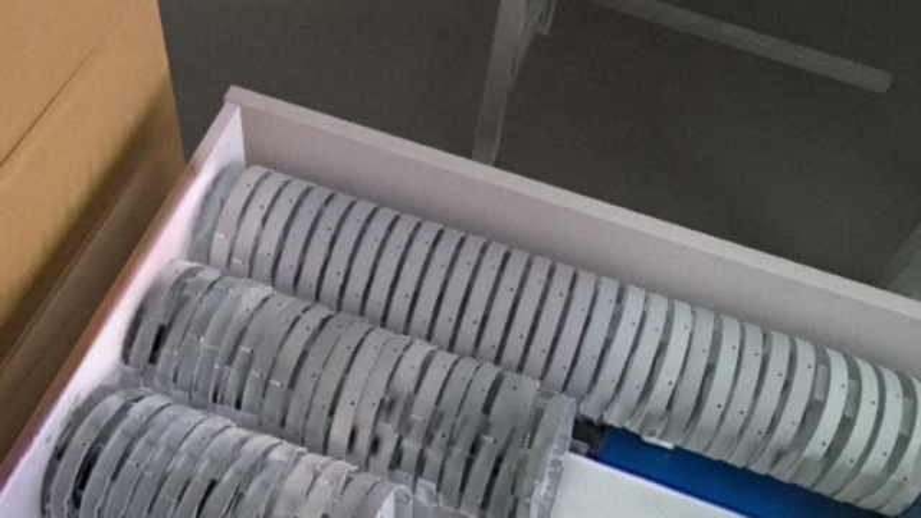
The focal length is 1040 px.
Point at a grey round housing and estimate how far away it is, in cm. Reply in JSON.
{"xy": [887, 405], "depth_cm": 74.1}
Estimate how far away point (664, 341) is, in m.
0.76
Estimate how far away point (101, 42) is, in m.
0.73
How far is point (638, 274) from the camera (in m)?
0.82
